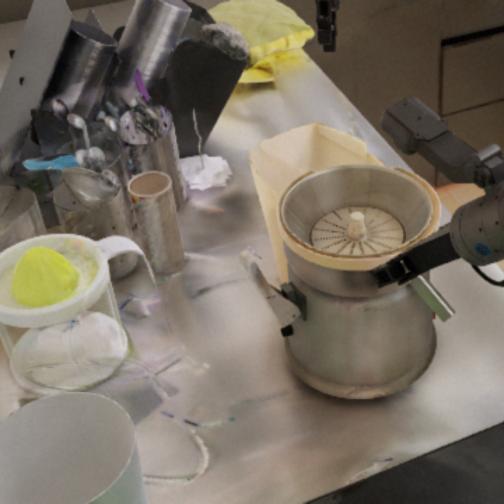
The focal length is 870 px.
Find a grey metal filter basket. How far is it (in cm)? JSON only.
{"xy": [340, 195], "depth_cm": 111.4}
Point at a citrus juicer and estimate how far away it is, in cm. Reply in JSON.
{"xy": [51, 269], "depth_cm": 106.9}
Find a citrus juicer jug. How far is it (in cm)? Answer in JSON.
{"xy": [67, 354], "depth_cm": 109.4}
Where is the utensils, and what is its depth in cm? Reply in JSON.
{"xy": [151, 107], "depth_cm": 139.8}
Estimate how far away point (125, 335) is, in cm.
120.6
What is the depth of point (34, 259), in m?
1.063
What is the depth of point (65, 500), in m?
0.963
